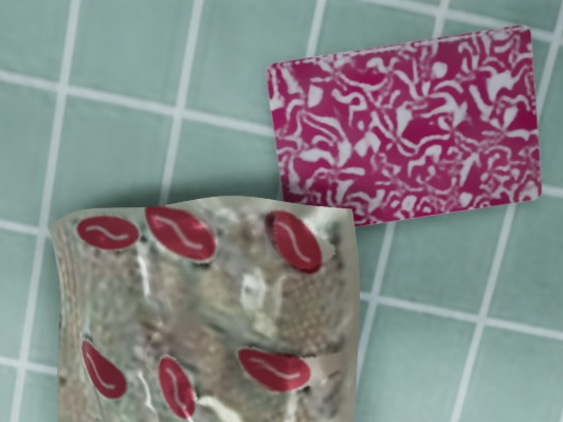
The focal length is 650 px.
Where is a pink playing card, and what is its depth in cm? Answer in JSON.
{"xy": [341, 115], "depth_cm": 21.4}
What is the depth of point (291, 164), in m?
0.217
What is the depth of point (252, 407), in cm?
18.9
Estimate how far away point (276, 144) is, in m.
0.215
